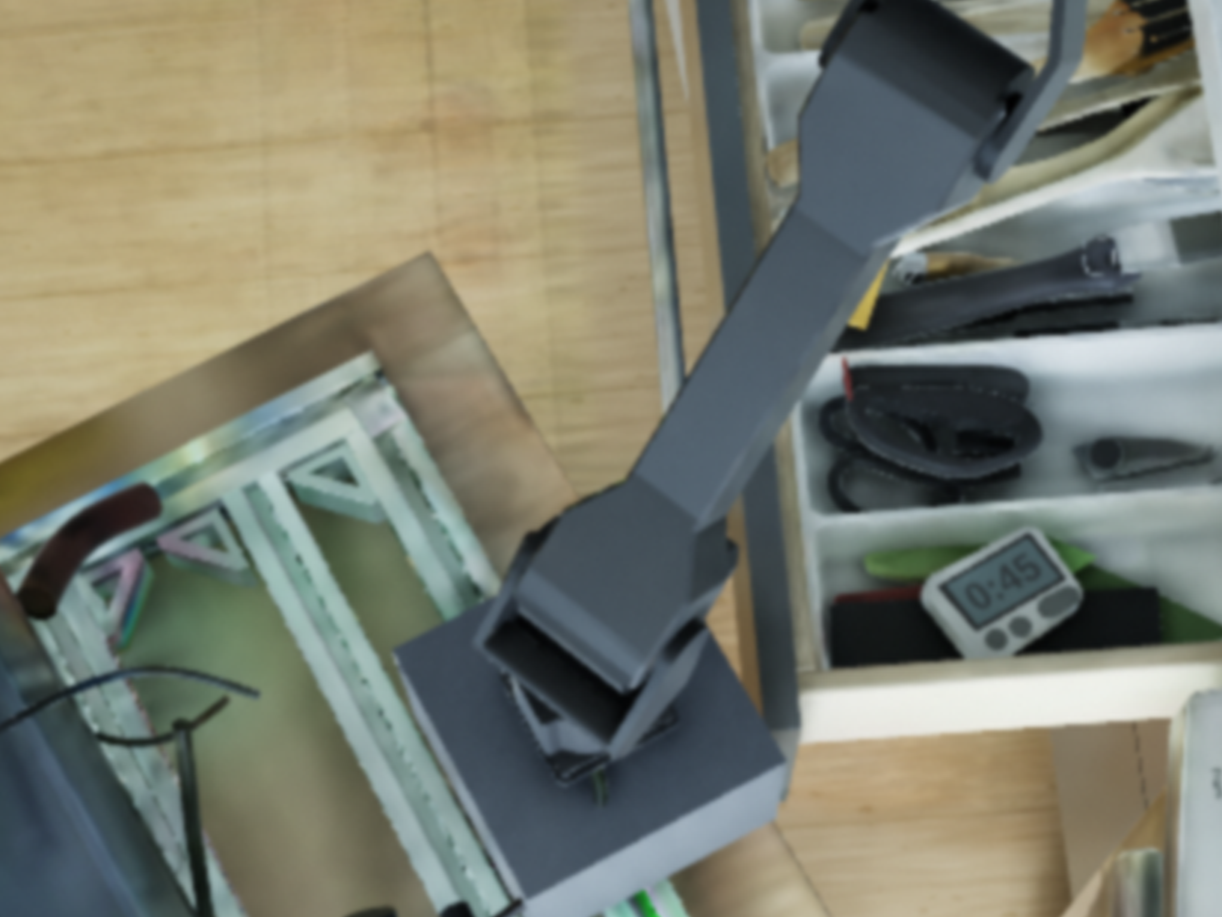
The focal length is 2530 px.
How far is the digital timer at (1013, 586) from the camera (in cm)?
136.8
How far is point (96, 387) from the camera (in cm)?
226.0
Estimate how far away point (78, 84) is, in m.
2.36
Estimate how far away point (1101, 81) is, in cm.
146.9
